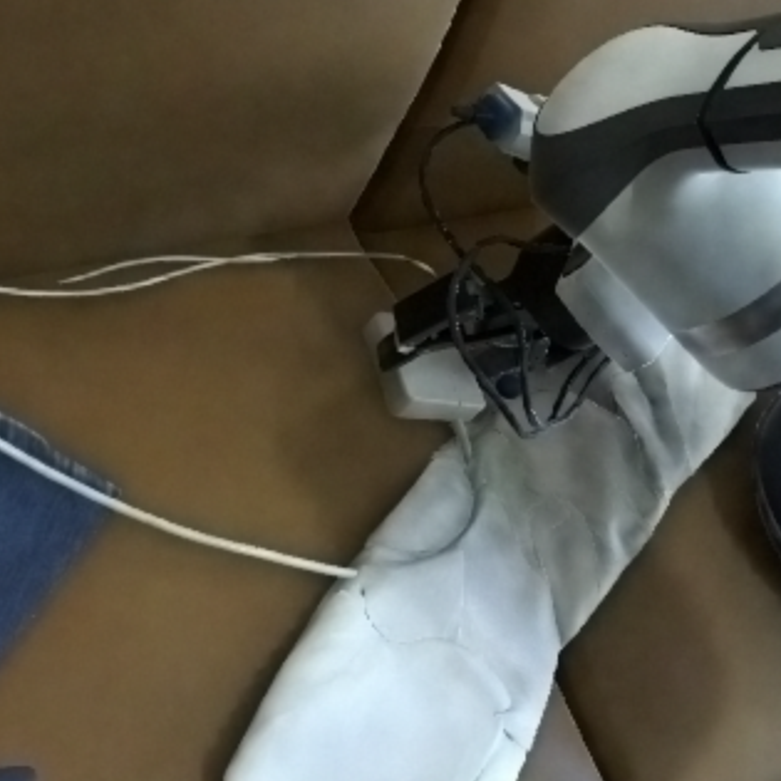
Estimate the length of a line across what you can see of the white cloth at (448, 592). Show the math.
Actual size ≈ 14.5 cm
Opposite edges: (364, 544), (557, 655)
Size in the image = √((557 − 364)² + (655 − 544)²) = 223 px
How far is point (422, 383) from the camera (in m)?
0.76
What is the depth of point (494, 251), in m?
0.87
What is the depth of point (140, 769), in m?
0.62
